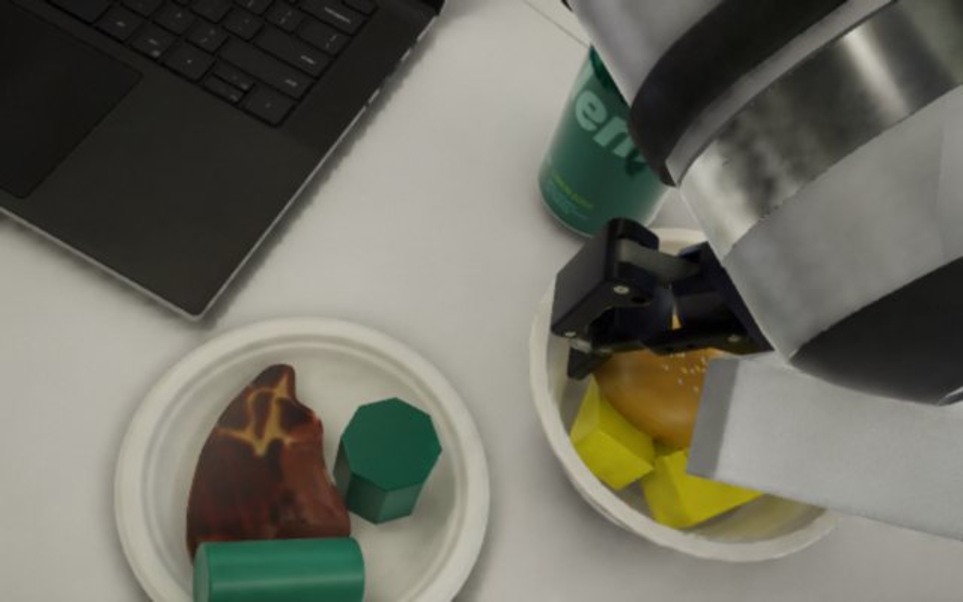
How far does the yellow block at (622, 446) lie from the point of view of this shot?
47.1 centimeters.

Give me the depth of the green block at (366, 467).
44.5 centimeters.

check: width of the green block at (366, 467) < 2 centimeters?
Nope.

